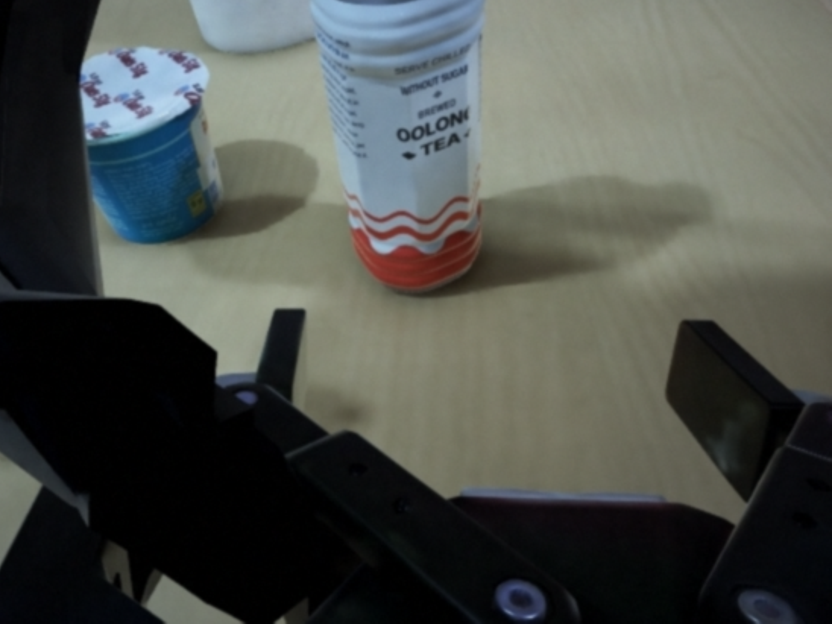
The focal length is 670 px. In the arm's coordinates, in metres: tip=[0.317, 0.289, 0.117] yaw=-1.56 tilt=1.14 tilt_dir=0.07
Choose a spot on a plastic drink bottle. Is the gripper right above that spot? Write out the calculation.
Plastic drink bottle: at (384, 47)
Going straight down, the gripper lands at: (477, 530)
Error right in the picture ≈ -0.023 m
Error up in the picture ≈ 0.119 m
Picture right, in the arm's axes = (cos(yaw), sin(yaw)) = (cos(-1.56), sin(-1.56)) = (0.011, -1.000)
Picture up, in the arm's axes = (-sin(yaw), cos(yaw)) = (1.000, 0.011)
Move = error right × picture right + error up × picture up = -0.023 × (0.011, -1.000) + 0.119 × (1.000, 0.011) = (0.119, 0.024) m
New position = tip + move = (0.317, 0.289) + (0.119, 0.024) = (0.436, 0.313) m
Distance to move = √(0.119² + 0.024²) = 0.121 m
Lined up (within 0.02 m)? 0.121 ≥ 0.02, so no
